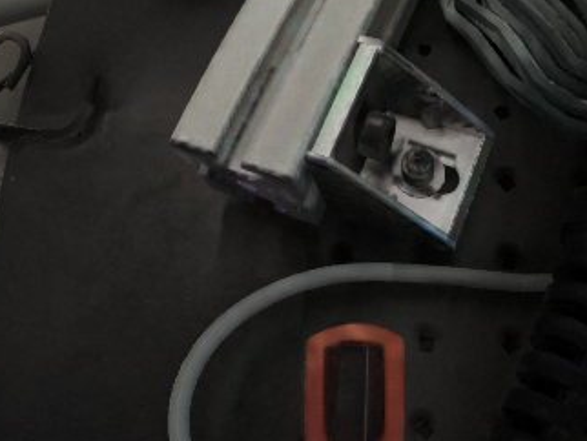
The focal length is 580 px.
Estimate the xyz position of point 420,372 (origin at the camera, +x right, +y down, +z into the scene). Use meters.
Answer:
(0.037, 0.044, 0.163)

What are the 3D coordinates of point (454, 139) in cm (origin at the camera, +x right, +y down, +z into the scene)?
(4.9, -2.6, 17.4)

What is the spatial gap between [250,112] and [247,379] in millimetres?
85

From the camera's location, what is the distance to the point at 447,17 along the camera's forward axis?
0.19 meters

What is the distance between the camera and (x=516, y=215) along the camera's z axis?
0.560ft

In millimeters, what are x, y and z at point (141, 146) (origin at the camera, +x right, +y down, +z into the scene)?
(-59, -30, 221)

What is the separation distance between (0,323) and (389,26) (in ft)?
0.60

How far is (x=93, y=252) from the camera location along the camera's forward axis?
0.21m

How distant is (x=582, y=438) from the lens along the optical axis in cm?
14.6

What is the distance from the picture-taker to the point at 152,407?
0.19 meters

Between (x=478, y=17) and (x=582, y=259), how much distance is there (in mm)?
89

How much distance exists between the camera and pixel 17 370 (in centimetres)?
20.5

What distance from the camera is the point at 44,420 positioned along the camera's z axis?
197mm

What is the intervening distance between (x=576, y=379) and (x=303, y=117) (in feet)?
0.31

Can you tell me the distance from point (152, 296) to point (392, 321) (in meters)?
0.09

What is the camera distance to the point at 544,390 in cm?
11.9

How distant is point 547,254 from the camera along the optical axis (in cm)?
16.5
